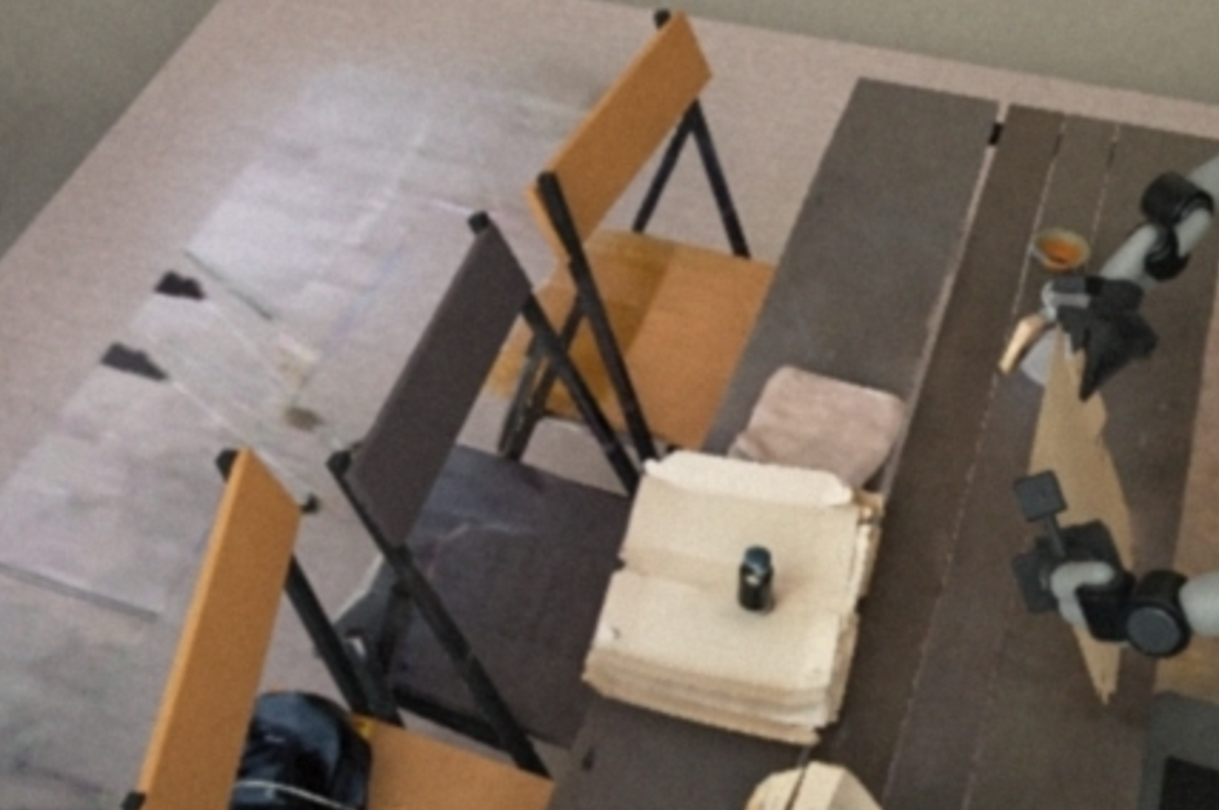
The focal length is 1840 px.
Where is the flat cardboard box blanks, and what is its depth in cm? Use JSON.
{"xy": [697, 529], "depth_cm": 224.4}
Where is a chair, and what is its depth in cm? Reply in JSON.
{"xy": [438, 626], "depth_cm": 225.1}
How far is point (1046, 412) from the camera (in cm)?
195.5
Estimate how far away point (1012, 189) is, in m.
2.763
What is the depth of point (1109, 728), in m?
2.046
